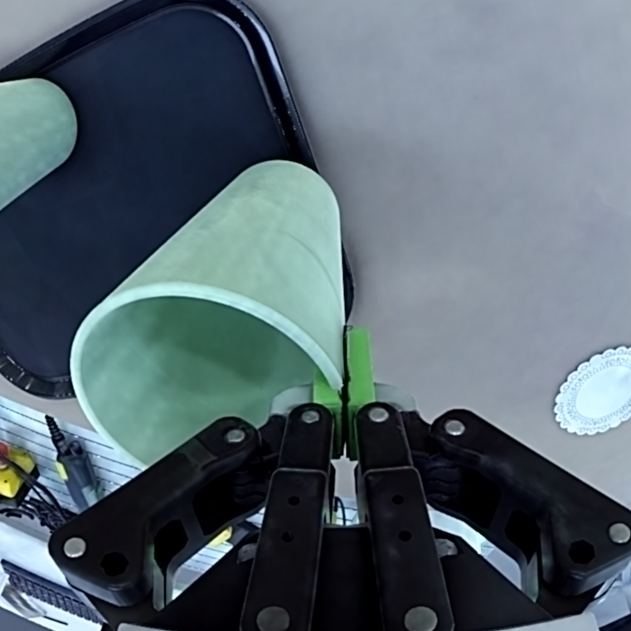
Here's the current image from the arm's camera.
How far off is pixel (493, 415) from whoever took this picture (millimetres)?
404

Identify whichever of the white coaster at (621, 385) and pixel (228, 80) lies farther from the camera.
white coaster at (621, 385)

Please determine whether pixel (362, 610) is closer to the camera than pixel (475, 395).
Yes

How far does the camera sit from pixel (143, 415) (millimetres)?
178

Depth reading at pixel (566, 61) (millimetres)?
252

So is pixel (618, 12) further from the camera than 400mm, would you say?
No

